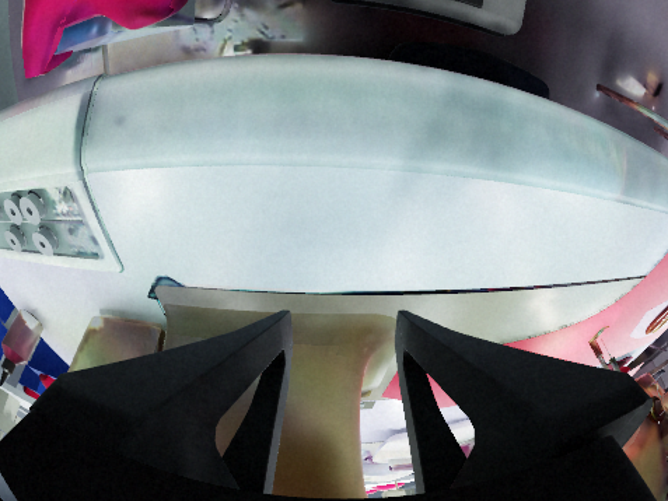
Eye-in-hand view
Lining the jaws up with the oil bottle at (24, 322) requires a translation of 338 mm to the left and 79 mm down.
Point (248, 242) is positioned to the gripper's left.
Relative to where the gripper currently aims, the bobbin at (49, 244) lies 187 mm to the left and 18 mm up.
The planar move that aligns the end effector with point (587, 182) is 146 mm to the right and 50 mm up.
Aligning the claw with point (45, 163) in the gripper's own frame takes 163 mm to the left and 67 mm up.
The TCP, moving up or down in the tool frame to center on point (248, 242), needs to go 13 mm up.
